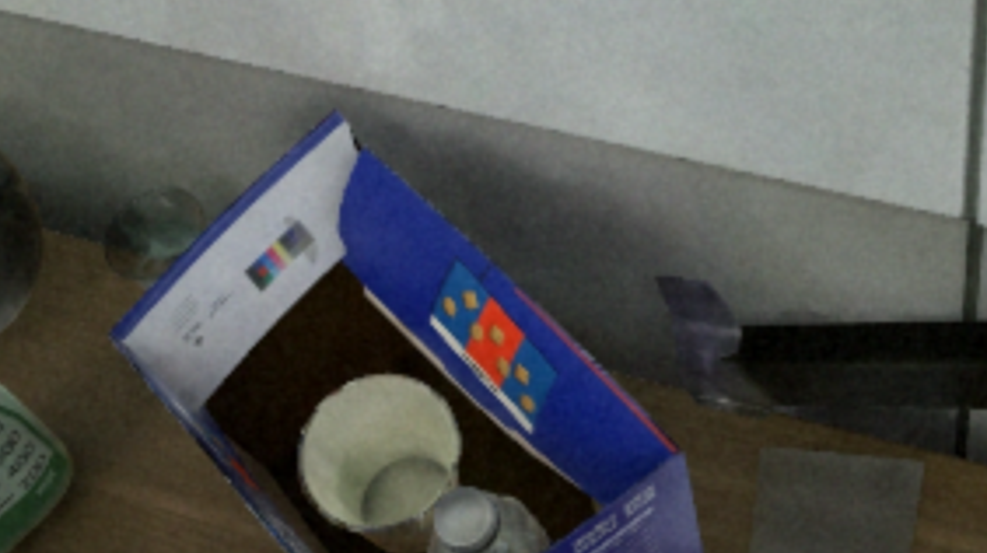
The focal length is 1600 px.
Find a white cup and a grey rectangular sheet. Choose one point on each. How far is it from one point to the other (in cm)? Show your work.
White cup: pixel (404, 467), depth ~ 97.2 cm
Grey rectangular sheet: pixel (827, 509), depth ~ 92.4 cm
Difference in the image plane ~ 25.1 cm
Depth difference = 97.2 - 92.4 = 4.8 cm
Straight-line distance = sqrt(difference in the image plane**2 + depth difference**2) = sqrt(25.1**2 + 4.8**2) = 25.6 cm
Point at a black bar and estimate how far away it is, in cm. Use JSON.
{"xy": [754, 379], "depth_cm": 93.1}
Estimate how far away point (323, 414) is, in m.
0.887
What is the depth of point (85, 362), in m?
1.061
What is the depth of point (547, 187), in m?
0.884
